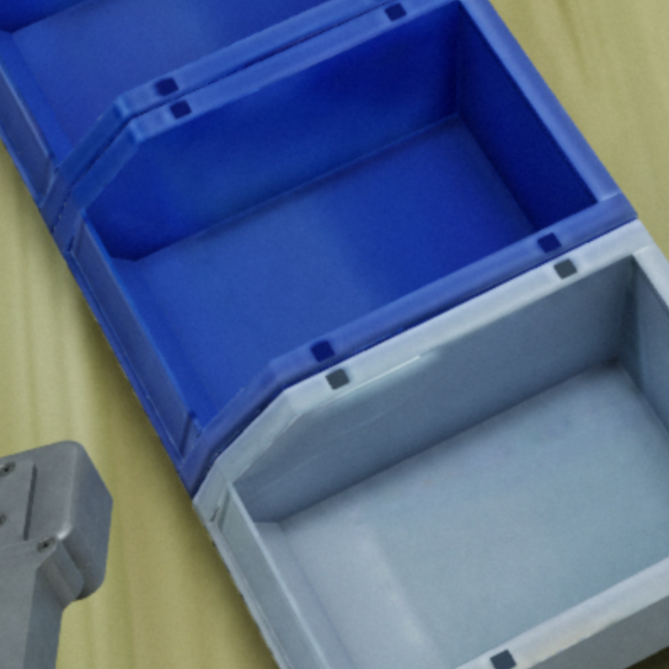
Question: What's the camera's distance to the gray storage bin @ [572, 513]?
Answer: Its depth is about 0.814m.

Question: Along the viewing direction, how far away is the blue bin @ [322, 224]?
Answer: I'd say 0.875m.

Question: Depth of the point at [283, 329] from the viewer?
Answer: It's about 0.854m away.

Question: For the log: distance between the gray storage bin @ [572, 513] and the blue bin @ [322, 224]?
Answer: Around 0.152m.

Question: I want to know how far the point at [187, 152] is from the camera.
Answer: About 0.827m.

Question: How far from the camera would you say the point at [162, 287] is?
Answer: That's 0.865m.

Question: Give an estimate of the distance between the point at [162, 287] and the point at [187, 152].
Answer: I get 0.063m.

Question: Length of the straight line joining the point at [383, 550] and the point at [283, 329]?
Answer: It's about 0.097m.

